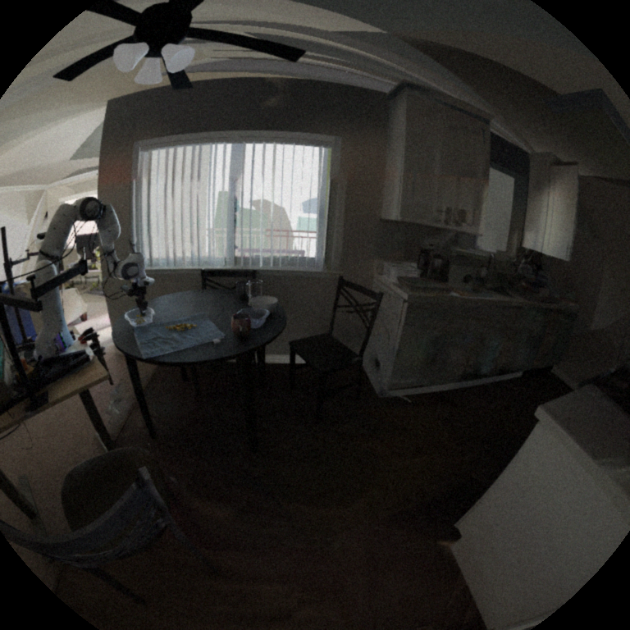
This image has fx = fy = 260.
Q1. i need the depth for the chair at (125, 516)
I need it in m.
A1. 0.30

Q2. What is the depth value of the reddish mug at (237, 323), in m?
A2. 1.18

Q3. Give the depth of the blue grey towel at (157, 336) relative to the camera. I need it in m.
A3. 1.11

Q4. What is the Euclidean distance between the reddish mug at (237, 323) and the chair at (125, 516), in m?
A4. 0.95

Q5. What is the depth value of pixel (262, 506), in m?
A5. 1.08

